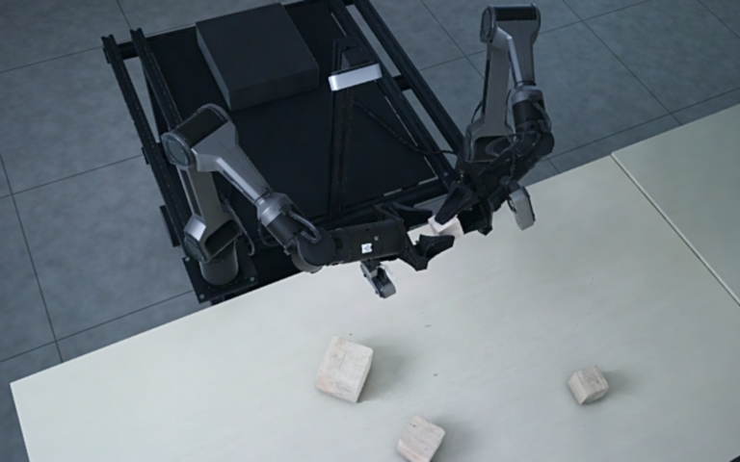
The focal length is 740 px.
Which one is closer to the lens, the wooden cube at x=440, y=230 or the storage box at x=275, y=63, in this image?
the wooden cube
Which is farther away in this picture, point x=95, y=105 or point x=618, y=173?
point x=95, y=105
Point x=335, y=217 — depth, in cm?
approx. 164 centimetres
what is distance of point x=619, y=187 to the camera
I need it in cm.
approx. 173 centimetres
Which has the larger depth value, point x=211, y=273 or point x=112, y=320?
point x=112, y=320
camera to point x=175, y=404 distance pls
I need it in cm.
approx. 136 centimetres
